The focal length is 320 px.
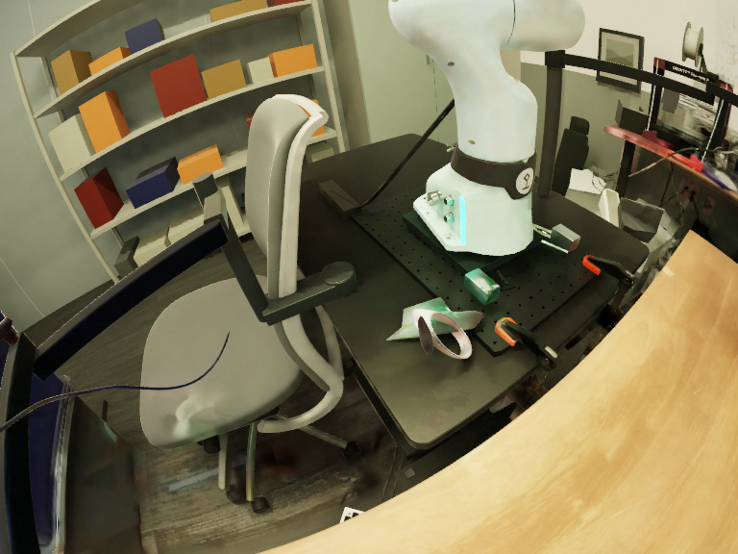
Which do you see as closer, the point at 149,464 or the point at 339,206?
the point at 339,206

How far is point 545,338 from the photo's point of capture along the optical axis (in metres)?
0.39

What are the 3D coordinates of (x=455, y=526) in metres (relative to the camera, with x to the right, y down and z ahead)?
(0.084, 0.242, 0.235)

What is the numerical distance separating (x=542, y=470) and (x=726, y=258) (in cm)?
71.3

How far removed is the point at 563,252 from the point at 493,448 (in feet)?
1.17

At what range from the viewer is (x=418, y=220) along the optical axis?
0.57m

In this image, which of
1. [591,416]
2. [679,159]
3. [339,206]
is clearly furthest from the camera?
[679,159]

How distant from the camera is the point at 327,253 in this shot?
1.969ft

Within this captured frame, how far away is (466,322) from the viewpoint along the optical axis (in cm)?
39.5

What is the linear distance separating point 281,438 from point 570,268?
3.532 ft

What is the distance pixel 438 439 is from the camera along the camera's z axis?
318mm

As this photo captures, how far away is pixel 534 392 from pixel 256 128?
2.458ft

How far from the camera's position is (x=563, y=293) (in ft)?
1.39

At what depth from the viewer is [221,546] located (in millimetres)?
727

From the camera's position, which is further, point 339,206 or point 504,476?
point 339,206

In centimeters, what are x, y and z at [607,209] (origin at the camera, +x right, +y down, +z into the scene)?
(98.7, -28.0, 104.2)

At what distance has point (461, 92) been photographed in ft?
1.08
